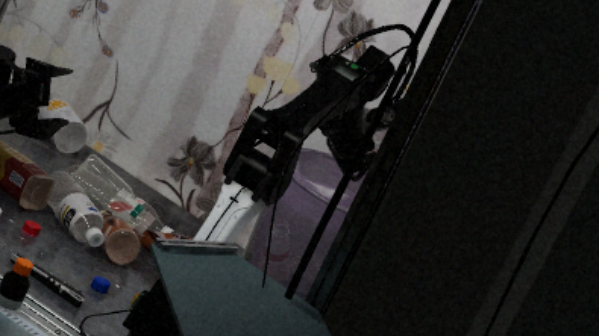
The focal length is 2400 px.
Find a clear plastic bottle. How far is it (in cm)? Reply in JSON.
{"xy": [76, 200], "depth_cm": 414.8}
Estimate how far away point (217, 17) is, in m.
4.502
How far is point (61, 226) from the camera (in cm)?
417.7
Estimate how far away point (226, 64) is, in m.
4.508
